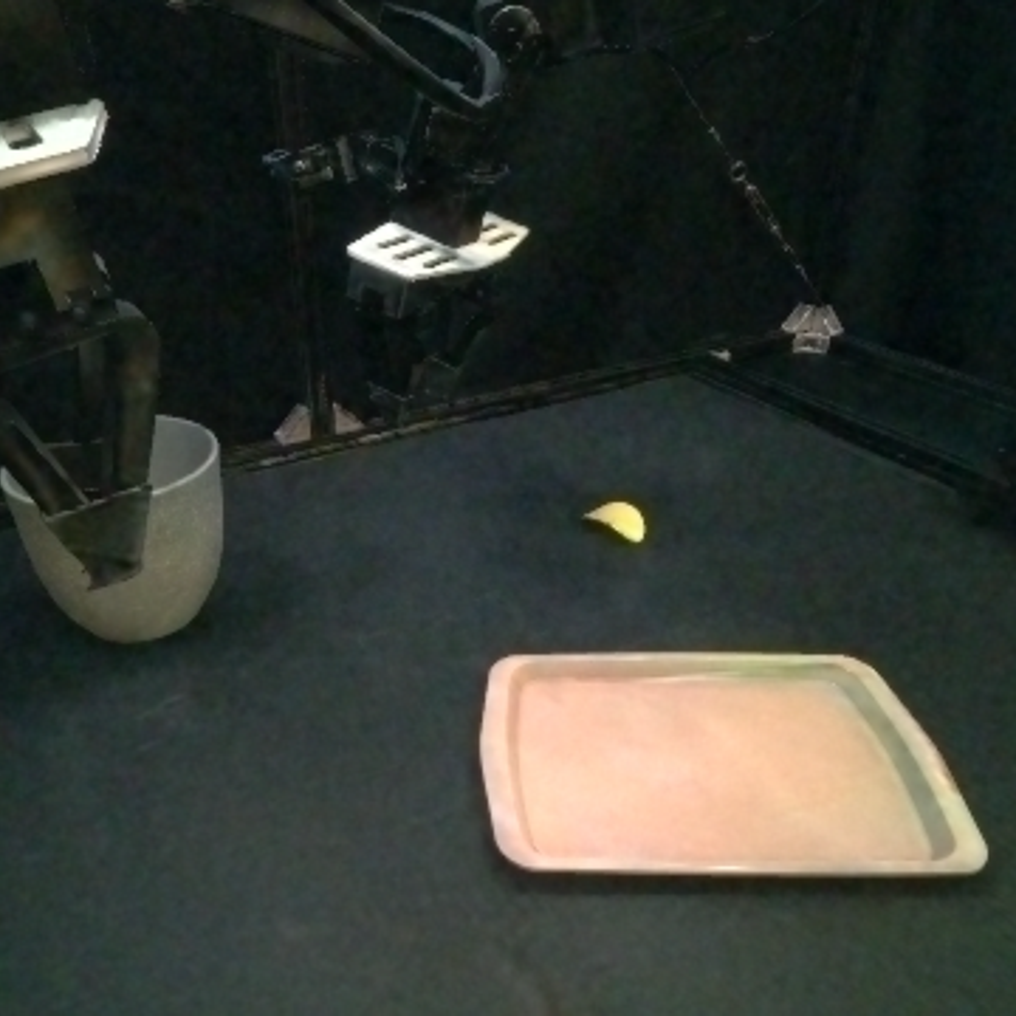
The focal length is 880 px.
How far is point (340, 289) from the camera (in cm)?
77.9
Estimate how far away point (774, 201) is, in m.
0.939
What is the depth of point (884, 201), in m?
0.920
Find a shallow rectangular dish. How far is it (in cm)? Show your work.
Location: (819, 749)
Edge pixels: (480, 763), (944, 763)
Size in the image = 944 - 480 = 464 px
Actual size ≈ 22.8 cm
Depth = focal length * actual size / size in the image = 880 * 22.8 / 464 = 43.2 cm
